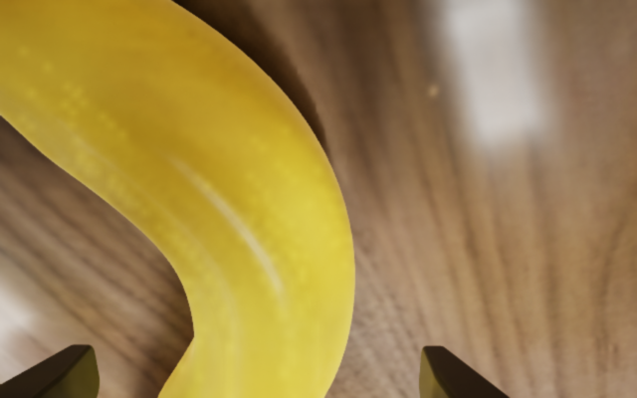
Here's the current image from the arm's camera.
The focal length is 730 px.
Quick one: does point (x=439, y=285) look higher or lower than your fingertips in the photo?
Higher
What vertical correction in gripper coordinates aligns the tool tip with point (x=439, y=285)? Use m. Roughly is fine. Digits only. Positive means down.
0.01
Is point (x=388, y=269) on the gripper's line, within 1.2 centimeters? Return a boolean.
False
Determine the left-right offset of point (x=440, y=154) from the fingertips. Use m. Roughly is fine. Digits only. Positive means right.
0.04
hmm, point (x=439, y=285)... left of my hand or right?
right
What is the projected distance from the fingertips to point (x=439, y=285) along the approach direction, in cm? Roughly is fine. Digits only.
4
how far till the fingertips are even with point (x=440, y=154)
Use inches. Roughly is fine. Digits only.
1
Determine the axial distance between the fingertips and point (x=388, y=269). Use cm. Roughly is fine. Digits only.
4
